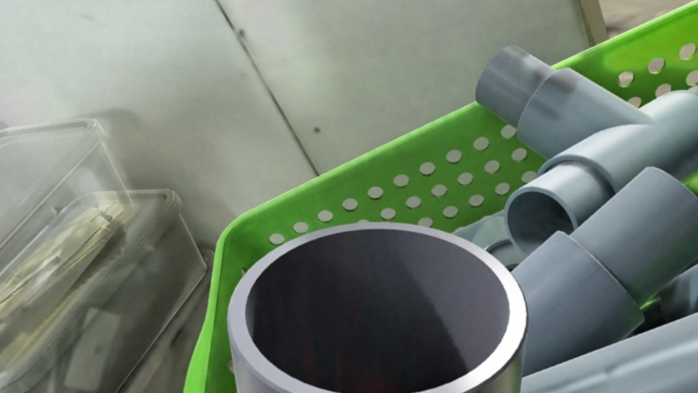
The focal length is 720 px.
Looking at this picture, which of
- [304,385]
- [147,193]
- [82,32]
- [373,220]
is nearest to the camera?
[304,385]

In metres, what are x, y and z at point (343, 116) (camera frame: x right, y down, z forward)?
(-0.003, -0.048, 0.439)

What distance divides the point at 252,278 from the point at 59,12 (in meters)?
0.439

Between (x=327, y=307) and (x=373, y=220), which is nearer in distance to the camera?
(x=327, y=307)

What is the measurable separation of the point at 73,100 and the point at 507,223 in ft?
1.211

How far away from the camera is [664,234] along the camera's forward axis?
0.212 meters

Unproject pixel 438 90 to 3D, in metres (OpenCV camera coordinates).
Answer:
(0.052, -0.062, 0.420)

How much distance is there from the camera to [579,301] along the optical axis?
210mm

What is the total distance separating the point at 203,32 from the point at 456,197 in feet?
0.585

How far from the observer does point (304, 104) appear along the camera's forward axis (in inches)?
17.24

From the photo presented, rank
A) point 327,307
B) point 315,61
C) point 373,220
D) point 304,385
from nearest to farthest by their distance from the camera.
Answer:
point 304,385, point 327,307, point 373,220, point 315,61

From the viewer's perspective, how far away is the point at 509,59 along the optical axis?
31.5 cm

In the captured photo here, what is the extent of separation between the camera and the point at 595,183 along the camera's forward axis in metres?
0.253

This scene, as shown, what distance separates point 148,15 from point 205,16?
0.135ft

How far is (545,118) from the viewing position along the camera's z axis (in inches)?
11.74

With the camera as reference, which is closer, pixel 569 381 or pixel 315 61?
pixel 569 381

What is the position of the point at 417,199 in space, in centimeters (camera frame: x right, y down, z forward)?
(4.5, 0.2, 47.0)

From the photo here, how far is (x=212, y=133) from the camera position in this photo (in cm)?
48.1

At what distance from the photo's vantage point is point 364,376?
0.098 m

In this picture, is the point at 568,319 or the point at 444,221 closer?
the point at 568,319

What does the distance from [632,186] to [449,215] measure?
25.2cm

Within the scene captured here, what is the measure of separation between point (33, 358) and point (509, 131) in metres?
0.306

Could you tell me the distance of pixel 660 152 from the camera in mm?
273
